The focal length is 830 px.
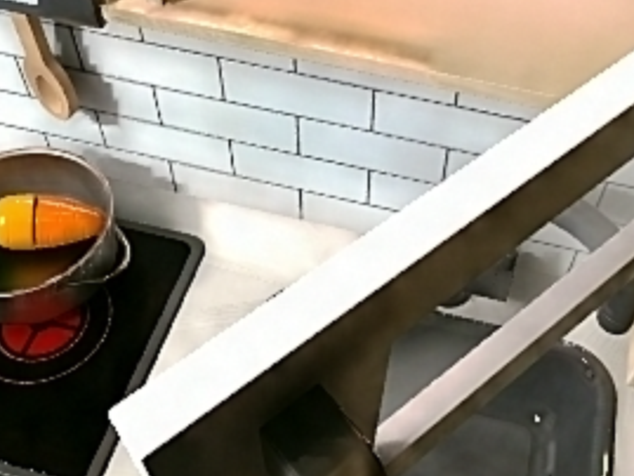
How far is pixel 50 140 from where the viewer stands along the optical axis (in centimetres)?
62.8

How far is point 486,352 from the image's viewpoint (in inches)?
9.18

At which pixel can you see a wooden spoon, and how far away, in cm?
[60,88], 53.1 cm

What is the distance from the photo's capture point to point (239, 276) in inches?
23.23

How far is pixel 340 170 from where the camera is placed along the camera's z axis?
560 millimetres

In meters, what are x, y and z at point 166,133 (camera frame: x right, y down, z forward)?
(-0.103, -0.074, 0.582)

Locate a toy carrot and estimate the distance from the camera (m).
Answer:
(60, 227), 0.578 m

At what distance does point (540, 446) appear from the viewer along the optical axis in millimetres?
572

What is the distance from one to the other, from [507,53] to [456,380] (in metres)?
0.162

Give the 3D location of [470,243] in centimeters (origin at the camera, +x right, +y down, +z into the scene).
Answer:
(2.7, 0.1, 14.4)

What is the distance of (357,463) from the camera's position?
0.444 ft

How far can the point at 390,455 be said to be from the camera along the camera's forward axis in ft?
0.715

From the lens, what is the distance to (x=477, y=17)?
34.8cm

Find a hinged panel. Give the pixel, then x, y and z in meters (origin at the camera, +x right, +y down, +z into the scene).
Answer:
[243,453], at (-0.012, 0.036, 0.141)
